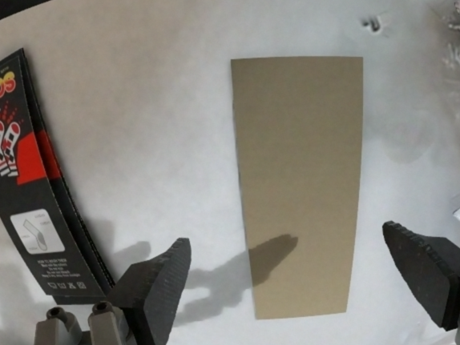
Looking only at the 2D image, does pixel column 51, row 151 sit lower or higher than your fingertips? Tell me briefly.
In the 2D image, pixel column 51, row 151 appears higher than the fingertips.

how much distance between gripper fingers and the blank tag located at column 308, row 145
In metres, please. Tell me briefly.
0.050 m away.

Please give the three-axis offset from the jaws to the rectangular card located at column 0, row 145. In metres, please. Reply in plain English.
Approximately 0.176 m to the left, 0.045 m up and 0.018 m forward.

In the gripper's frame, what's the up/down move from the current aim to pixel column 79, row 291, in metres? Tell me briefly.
I'd say 0.063 m down.

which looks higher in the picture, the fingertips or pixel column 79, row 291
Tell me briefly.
In the picture, the fingertips appear higher than pixel column 79, row 291.

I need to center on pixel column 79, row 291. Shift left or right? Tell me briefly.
From what I can see, left.

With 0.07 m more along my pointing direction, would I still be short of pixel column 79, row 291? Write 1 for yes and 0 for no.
0

